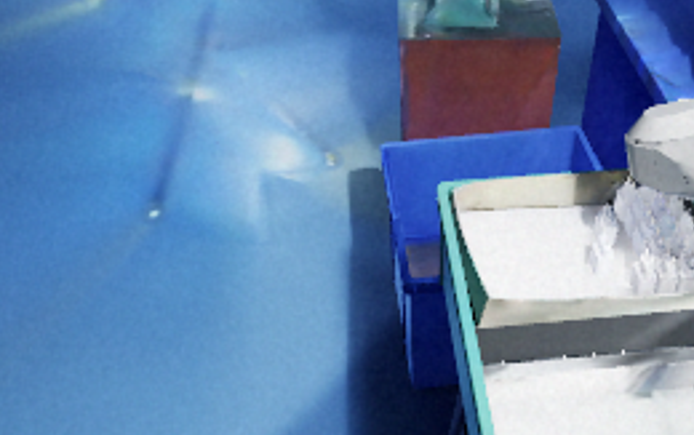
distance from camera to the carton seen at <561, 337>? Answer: 116.5 centimetres
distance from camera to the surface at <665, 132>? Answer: 96.7 centimetres
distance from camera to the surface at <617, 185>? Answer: 127.0 centimetres
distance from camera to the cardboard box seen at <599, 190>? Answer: 127.4 centimetres
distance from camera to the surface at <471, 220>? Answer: 128.2 centimetres
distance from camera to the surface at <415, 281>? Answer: 157.1 centimetres
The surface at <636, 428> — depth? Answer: 119.6 centimetres
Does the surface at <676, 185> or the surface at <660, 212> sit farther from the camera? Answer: the surface at <660, 212>
